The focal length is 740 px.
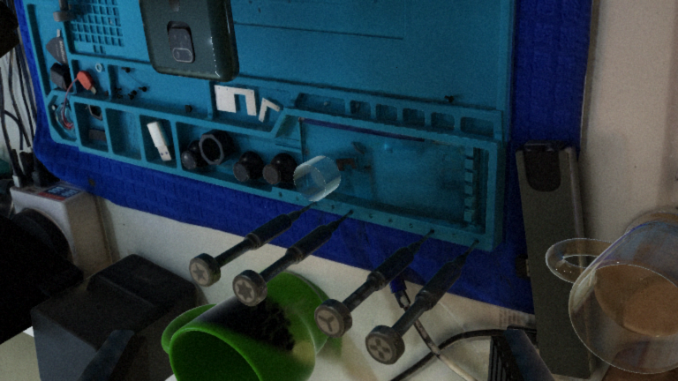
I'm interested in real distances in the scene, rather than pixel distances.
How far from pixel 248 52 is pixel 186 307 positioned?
248mm

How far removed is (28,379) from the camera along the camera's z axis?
34.28 inches

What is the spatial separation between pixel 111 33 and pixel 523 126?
0.344 metres

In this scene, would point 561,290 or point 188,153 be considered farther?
point 188,153

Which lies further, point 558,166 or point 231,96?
point 231,96

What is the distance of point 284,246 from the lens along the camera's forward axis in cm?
56.3

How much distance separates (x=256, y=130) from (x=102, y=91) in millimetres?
176

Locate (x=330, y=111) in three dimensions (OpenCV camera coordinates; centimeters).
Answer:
(-0.6, -5.2, 48.3)

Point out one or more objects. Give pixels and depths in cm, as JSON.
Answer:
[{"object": "screwdriver", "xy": [383, 349], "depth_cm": 36.5}, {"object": "metal shield plate", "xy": [225, 104], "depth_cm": 53.8}, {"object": "glass mug", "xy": [639, 283], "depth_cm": 36.5}, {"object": "small black knob", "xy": [279, 165], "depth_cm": 52.0}]

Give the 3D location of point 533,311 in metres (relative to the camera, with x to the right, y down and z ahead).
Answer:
(0.121, 0.076, 0.459)

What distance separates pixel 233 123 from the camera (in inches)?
21.06

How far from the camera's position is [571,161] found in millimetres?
400

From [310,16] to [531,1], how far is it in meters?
0.147

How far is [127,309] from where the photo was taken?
0.611m

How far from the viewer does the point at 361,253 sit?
1.711 ft

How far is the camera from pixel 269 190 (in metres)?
0.536

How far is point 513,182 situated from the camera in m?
0.434

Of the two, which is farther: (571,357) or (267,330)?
(267,330)
